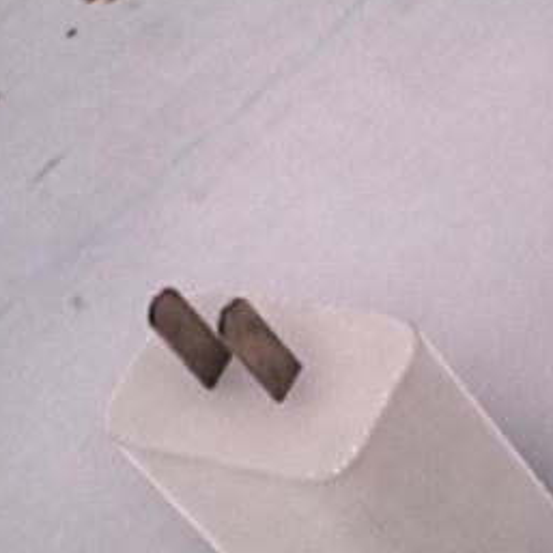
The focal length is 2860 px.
The white usb charger plug at (289, 418) is at a depth of 37.9 cm.
Between point (248, 515) and point (534, 89), the object deeper in the scene is point (534, 89).
Comparing how far point (74, 267) and point (508, 334) are from the camera, the nearer is point (508, 334).
As the crow flies, point (248, 515) to the white usb charger plug at (289, 418) is 2.0 cm.
Point (209, 121) lies at roughly 51.4 cm from the camera.
Point (252, 287) has a depth from the camera of 47.9 cm.
